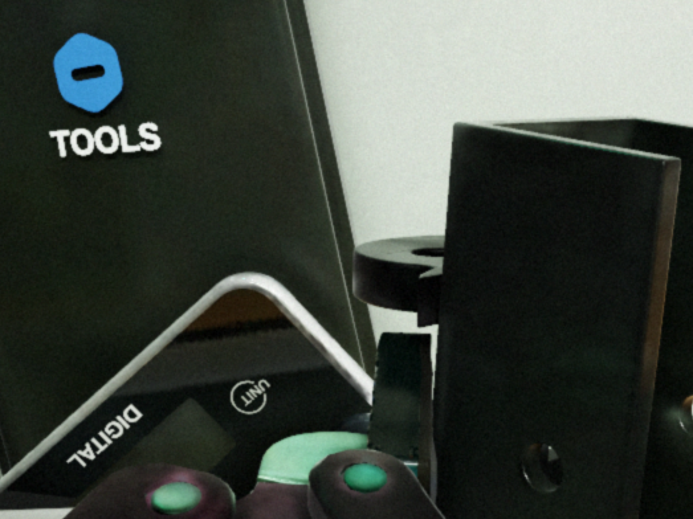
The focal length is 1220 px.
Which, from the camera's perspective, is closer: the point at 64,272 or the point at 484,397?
the point at 484,397

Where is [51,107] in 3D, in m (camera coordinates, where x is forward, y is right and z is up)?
(0.362, -0.087, 0.044)

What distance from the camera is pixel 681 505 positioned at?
0.165 m

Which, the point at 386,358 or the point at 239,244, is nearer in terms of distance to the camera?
the point at 386,358

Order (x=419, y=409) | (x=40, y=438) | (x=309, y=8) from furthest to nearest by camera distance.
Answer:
(x=40, y=438) → (x=309, y=8) → (x=419, y=409)

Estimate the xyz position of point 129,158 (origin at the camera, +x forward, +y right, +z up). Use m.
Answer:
(0.357, -0.063, 0.029)

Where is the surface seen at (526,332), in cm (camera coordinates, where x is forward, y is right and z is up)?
(14.1, 2.1, -0.9)

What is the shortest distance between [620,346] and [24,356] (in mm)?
289

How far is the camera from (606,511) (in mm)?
135

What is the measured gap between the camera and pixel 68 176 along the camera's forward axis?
36.5 cm

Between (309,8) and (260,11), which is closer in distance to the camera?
(260,11)

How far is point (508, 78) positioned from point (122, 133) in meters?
0.111

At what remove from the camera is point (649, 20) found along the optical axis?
329 mm

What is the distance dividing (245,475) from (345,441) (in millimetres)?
223

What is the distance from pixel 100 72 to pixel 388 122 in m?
0.084

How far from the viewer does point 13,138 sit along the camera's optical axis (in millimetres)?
368

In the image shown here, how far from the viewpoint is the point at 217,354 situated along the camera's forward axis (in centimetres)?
34.5

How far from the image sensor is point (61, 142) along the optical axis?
0.360 m

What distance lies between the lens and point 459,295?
149 millimetres

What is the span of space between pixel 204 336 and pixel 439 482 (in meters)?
0.196

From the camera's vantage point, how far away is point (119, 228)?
363 mm

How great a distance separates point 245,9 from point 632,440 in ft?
0.759

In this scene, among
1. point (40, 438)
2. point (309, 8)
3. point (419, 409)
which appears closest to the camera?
point (419, 409)
